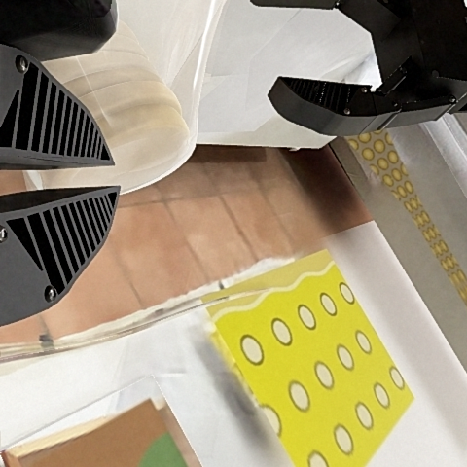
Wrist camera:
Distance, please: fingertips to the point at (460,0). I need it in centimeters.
It measures 34.4 cm.
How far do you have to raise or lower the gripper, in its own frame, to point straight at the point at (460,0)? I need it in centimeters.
The TCP, moving up or down in gripper coordinates to center on the point at (460,0), needs to go 11.2 cm up.
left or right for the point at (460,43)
Should be right.
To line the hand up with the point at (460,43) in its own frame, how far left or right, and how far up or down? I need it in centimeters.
The gripper should go 12.7 cm to the right and 8.1 cm up.
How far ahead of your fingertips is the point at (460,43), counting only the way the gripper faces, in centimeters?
28.1 cm or so.
